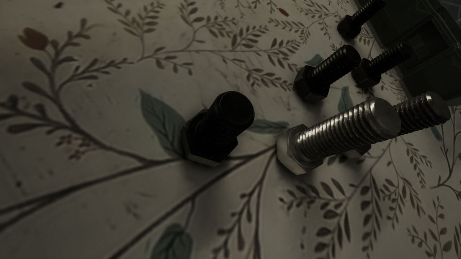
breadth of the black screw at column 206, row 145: 2.2 cm.
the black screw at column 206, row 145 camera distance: 7.8 cm.
